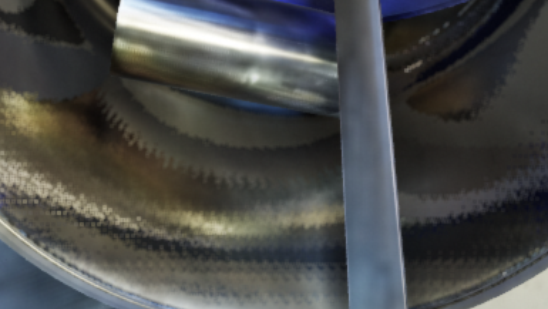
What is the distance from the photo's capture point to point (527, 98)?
30.3cm

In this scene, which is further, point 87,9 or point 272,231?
point 87,9

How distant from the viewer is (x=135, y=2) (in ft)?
1.03

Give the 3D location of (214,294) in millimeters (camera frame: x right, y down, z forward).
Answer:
(-15, 35, 283)

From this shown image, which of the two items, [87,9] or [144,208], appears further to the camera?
[87,9]

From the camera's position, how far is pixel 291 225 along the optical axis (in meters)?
0.31

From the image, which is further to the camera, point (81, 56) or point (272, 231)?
point (81, 56)

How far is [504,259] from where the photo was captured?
270mm

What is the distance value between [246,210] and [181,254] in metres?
0.03

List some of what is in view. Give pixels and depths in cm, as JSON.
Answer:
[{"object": "shiny metal cylinder", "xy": [255, 66], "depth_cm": 31.7}]

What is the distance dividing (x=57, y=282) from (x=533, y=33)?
0.775 feet

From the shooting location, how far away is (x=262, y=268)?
29.4cm

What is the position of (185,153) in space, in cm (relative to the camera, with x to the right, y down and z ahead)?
(-2.5, 0.0, 32.5)

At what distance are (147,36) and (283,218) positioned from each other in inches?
2.43

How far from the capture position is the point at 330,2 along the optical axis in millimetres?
329

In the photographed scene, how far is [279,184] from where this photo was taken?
323 mm

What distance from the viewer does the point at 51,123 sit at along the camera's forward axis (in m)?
0.30

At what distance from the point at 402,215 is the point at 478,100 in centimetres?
4.3
